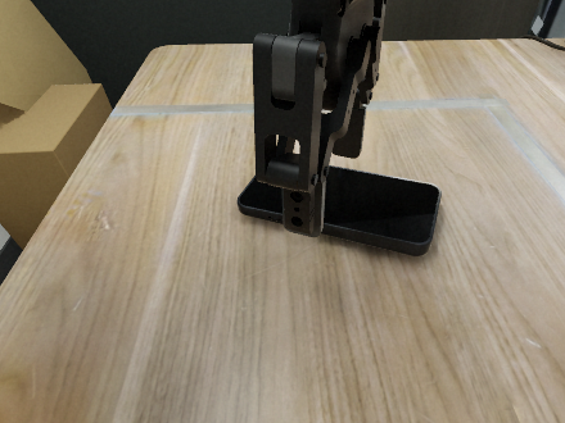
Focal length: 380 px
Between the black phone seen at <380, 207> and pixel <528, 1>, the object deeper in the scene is pixel <528, 1>.
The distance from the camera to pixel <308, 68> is 137 mm.
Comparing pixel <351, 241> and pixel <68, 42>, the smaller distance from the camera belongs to pixel <351, 241>.
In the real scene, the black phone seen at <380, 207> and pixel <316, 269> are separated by 77 mm, point to point.
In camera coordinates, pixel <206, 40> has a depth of 1753 mm.
